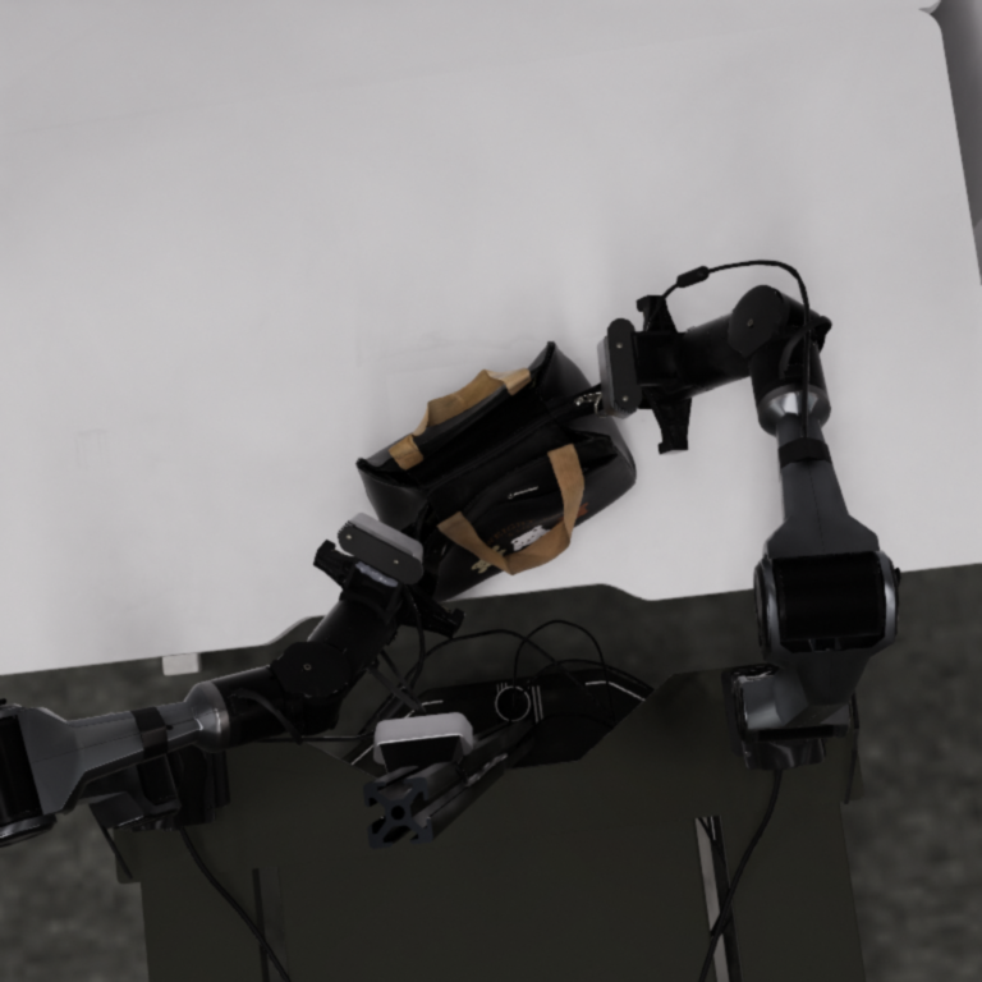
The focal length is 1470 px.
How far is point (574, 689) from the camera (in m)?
2.113
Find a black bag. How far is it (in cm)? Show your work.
Pixel: (505, 490)
Edge pixels: (453, 392), (551, 559)
Size in pixels = √((551 − 453)² + (559 − 392)²) = 194 px
Real size ≈ 20.2 cm
Depth = focal length × real size ÷ size in pixels = 1470 × 20.2 ÷ 194 = 153.1 cm
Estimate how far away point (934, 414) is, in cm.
152.9
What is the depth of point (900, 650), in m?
2.229
